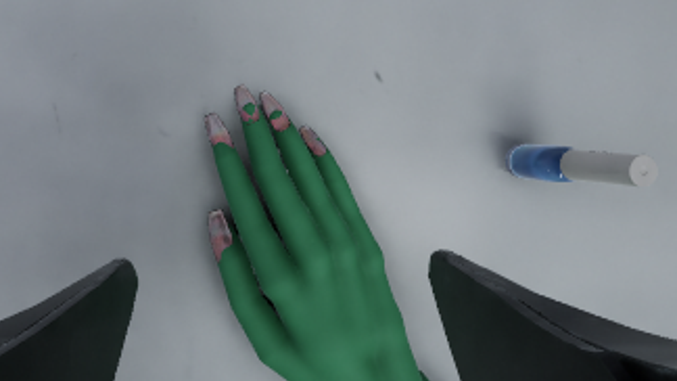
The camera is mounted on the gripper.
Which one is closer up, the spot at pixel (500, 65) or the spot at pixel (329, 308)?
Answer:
spot at pixel (329, 308)
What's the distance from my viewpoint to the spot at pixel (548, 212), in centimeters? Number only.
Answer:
33.3
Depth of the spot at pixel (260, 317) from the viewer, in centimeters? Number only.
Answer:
27.1
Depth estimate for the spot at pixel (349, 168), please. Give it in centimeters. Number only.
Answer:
29.6
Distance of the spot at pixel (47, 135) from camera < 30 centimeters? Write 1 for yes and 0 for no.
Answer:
1
